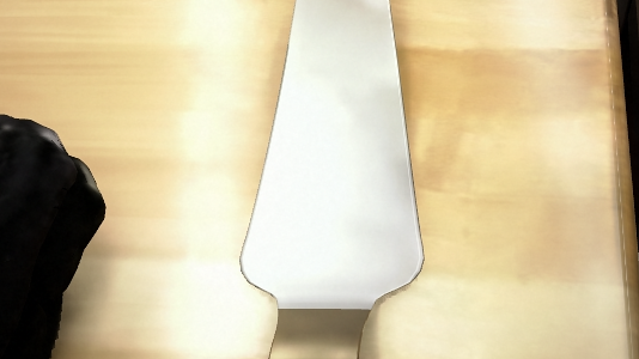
depth of the utensil located at x=320, y=166 -> It's roughly 8.8 inches from the lens.
Relative to the camera, is the point at x=247, y=196 farther off than the point at x=407, y=335? -> yes
what depth is the point at x=73, y=308 at -> Roughly 8.5 inches.
At what distance from the camera does the point at x=600, y=117 appear? -> It's about 8.7 inches away.
What is the depth value of the point at x=115, y=290? -> Close to 8.5 inches.
